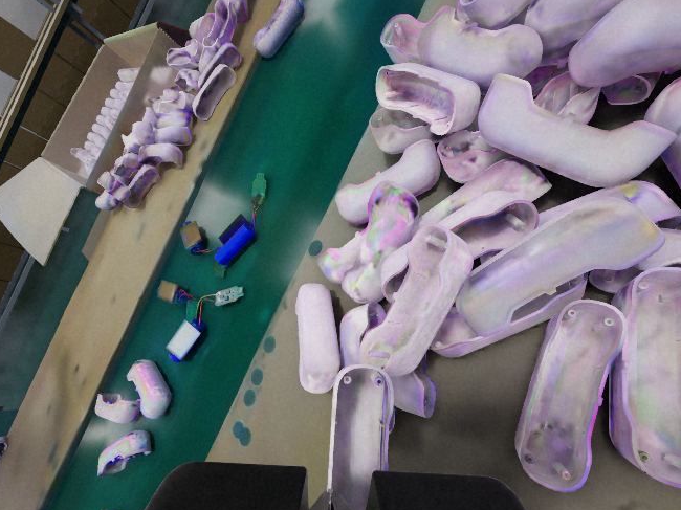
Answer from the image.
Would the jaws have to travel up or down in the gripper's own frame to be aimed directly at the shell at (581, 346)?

up

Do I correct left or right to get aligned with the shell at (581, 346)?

right

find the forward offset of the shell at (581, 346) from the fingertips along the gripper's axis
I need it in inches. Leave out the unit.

2.2

